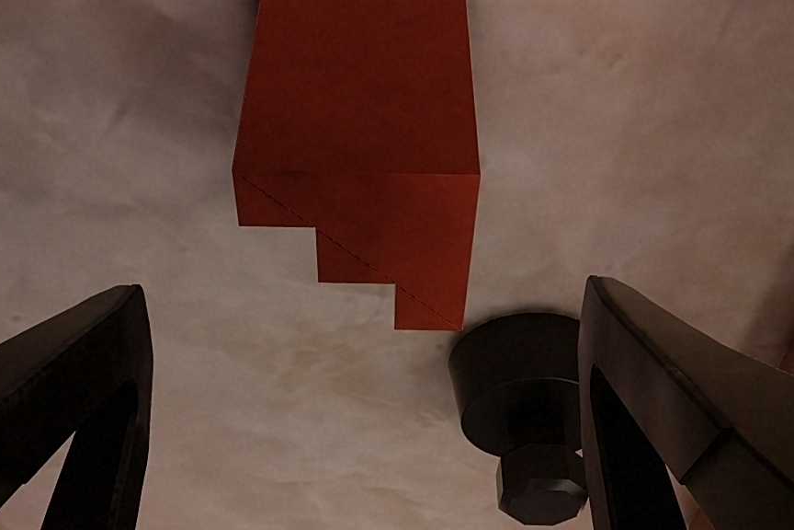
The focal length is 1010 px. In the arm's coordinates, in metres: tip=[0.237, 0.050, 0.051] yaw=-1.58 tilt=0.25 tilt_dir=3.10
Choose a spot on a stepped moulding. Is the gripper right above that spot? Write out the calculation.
Stepped moulding: pixel (340, 139)
Spot straight below the gripper: (368, 193)
Error right in the image ≈ -0.005 m
Error up in the image ≈ 0.005 m
Image right, in the arm's axes = (cos(yaw), sin(yaw)) = (cos(-1.58), sin(-1.58)) = (-0.009, -1.000)
Image up, in the arm's axes = (-sin(yaw), cos(yaw)) = (1.000, -0.009)
Move = error right · image right + error up · image up = -0.005 · (-0.009, -1.000) + 0.005 · (1.000, -0.009) = (0.005, 0.005) m
Target = tip + move = (0.237, 0.050) + (0.005, 0.005) = (0.242, 0.055) m
Length of the move = √(0.005² + 0.005²) = 0.007 m
Lined up (within 0.02 m)? 0.007 < 0.02, so yes
